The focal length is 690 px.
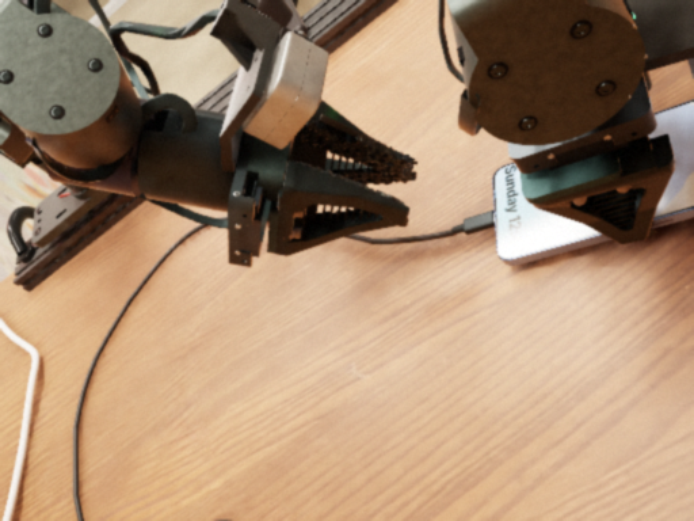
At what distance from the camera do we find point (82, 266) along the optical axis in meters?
0.751

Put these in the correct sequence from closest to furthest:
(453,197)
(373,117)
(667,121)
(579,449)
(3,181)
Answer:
(579,449), (667,121), (453,197), (373,117), (3,181)

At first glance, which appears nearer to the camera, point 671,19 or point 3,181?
point 671,19

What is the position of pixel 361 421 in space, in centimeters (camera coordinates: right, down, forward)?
(0.9, 10.2, 43.5)

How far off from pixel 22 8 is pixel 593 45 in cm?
24.7

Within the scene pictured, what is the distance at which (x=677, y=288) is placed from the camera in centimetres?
36.5

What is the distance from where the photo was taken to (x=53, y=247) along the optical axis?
76.5 cm

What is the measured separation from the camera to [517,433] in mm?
373

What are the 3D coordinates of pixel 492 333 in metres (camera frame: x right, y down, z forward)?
(0.088, 0.044, 0.415)

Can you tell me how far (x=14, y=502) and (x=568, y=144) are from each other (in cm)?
53.6

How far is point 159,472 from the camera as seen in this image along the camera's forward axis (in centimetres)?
51.5

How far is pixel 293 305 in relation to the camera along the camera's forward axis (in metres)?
0.527

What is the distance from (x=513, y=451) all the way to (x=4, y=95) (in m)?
0.304

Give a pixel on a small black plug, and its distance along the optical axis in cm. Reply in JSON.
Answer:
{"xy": [473, 227], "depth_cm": 44.7}

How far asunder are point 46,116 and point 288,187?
0.120 meters

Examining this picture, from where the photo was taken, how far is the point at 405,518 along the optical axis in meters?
0.384

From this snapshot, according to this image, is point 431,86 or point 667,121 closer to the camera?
point 667,121

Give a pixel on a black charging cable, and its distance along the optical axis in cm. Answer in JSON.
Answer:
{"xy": [77, 506], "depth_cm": 54.1}

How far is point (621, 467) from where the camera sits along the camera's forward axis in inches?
13.17
